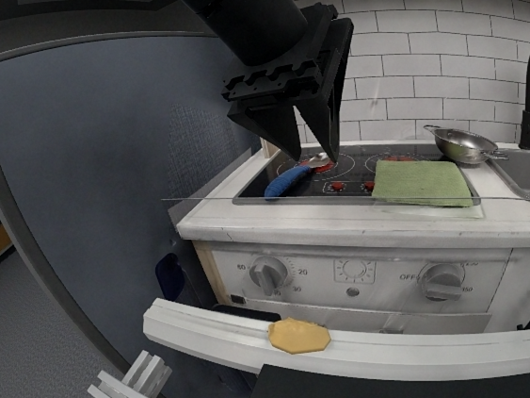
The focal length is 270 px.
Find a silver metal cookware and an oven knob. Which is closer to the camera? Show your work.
Silver metal cookware: pixel (470, 143), depth ~ 32.9 cm
Oven knob: pixel (262, 276), depth ~ 27.2 cm
Depths: 27.2 < 32.9
Closer to the camera: oven knob
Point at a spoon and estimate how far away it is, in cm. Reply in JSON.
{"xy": [316, 160], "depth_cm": 37.3}
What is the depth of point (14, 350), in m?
0.830
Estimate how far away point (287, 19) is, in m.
0.138
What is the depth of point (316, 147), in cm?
43.9
